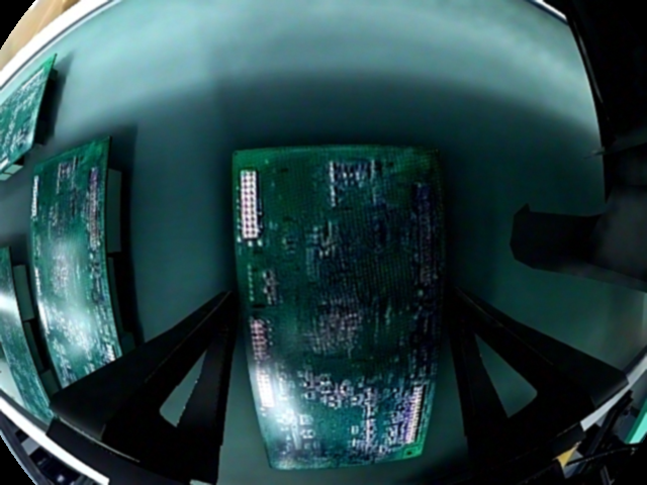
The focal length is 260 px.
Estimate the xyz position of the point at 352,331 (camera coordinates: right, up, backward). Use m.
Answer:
(0.012, -0.037, -0.101)

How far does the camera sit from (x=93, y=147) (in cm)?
9.2

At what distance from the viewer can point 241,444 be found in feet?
0.398

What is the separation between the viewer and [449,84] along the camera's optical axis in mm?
116

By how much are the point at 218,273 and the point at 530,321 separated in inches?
7.36

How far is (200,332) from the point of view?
0.070 metres

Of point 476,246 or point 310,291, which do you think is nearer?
point 310,291

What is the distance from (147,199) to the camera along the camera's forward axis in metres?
0.113

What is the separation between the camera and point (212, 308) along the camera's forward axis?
0.083m

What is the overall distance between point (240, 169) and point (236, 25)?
10.1 centimetres

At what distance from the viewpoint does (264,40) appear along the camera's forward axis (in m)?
0.111

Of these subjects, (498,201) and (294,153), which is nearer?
(294,153)

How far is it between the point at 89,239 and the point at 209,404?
100 mm

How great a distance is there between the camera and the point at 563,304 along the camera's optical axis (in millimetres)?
126

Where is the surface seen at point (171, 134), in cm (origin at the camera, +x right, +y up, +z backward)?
(-8.0, 5.6, -11.2)

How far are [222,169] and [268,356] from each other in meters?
0.087

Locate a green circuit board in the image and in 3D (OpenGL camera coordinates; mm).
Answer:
(338, 389), at (7, -65, -103)
